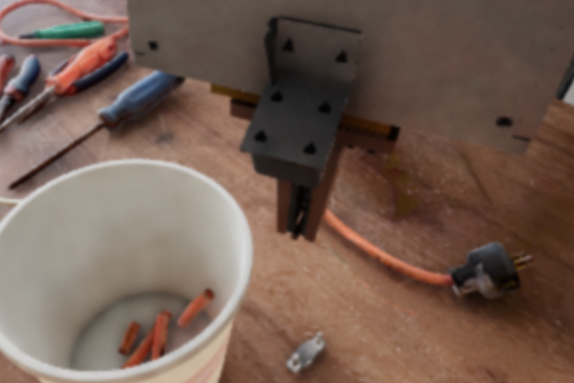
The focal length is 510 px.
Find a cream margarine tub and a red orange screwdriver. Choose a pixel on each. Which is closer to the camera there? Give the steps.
Cream margarine tub: at (90, 217), depth ≈ 31.8 cm
Red orange screwdriver: at (88, 61), depth ≈ 56.6 cm
Compare the depths: 31.8 < 56.6
Closer to the camera: cream margarine tub
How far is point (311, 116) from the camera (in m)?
0.163
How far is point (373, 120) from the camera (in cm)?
17.5
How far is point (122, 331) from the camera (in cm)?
35.2
